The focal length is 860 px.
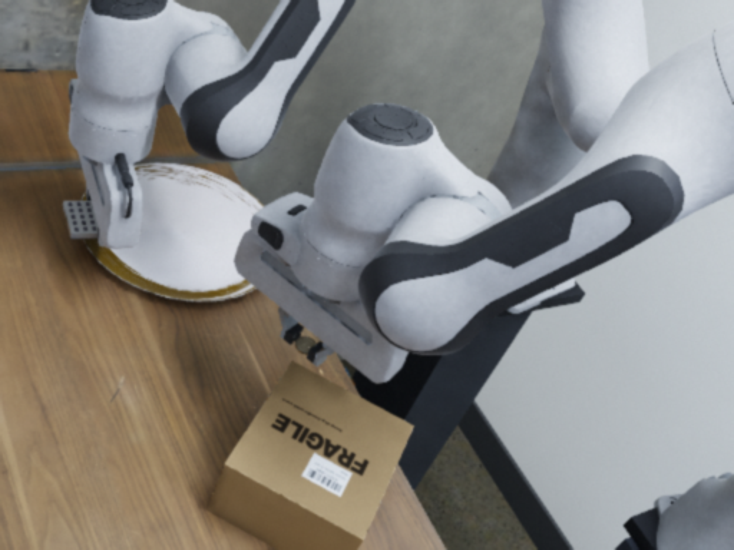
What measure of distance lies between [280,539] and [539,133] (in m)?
0.596

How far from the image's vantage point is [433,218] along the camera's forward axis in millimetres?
686

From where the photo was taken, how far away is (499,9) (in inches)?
63.48

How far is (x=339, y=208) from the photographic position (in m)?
0.724

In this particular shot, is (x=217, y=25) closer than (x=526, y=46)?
Yes

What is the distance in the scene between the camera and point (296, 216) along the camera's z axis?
31.76 inches

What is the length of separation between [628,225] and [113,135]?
1.795 ft

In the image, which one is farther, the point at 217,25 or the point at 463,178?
the point at 217,25

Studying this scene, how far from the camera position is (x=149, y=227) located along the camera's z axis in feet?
3.637

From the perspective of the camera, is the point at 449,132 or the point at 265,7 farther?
the point at 449,132

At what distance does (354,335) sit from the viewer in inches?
32.26

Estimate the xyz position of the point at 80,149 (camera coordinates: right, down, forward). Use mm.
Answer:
(-302, -133, 911)

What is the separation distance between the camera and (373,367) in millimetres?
823

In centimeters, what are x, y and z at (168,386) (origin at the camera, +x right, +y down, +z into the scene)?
(-21.8, 12.2, 94.4)

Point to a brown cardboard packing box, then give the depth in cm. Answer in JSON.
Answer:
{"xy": [317, 480], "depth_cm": 81.8}

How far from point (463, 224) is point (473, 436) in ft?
5.185

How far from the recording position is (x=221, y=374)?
97.9 centimetres

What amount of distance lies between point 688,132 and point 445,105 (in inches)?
47.09
